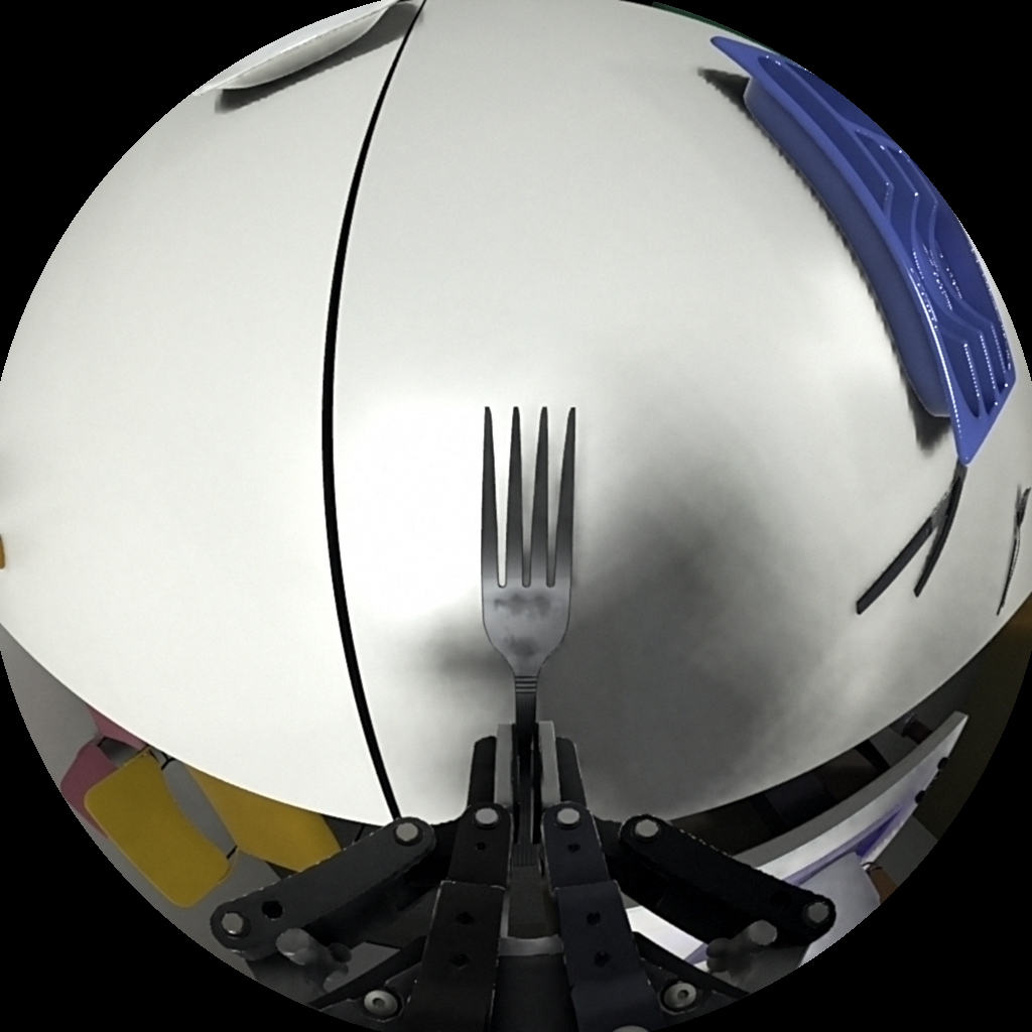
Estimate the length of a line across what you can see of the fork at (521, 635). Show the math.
Physical span ≈ 2.2 cm
Edges: (486, 635), (564, 637)
Span in pixels = √((564 - 486)² + (637 - 635)²) = 78 px
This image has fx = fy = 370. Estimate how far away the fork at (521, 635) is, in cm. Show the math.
Depth = focal length · physical span / span in pixels = 370 · 2.2 / 78 = 10.4 cm
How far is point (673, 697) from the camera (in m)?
0.155
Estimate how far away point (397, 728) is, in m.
0.155
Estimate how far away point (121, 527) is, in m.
0.139
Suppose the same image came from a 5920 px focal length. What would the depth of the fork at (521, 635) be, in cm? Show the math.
Depth = focal length · physical span / span in pixels = 5920 · 2.2 / 78 = 167.0 cm
